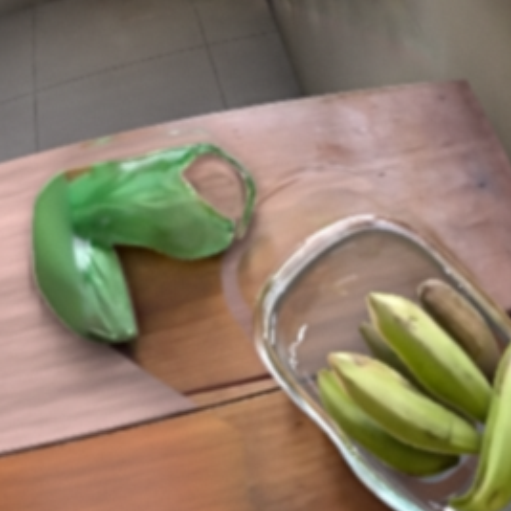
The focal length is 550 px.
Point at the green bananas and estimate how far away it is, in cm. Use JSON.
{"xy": [400, 427], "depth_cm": 36.8}
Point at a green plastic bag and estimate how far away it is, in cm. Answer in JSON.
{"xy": [100, 307], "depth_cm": 44.5}
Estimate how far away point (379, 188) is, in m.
0.526
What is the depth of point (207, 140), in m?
0.543
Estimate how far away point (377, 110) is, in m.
0.562
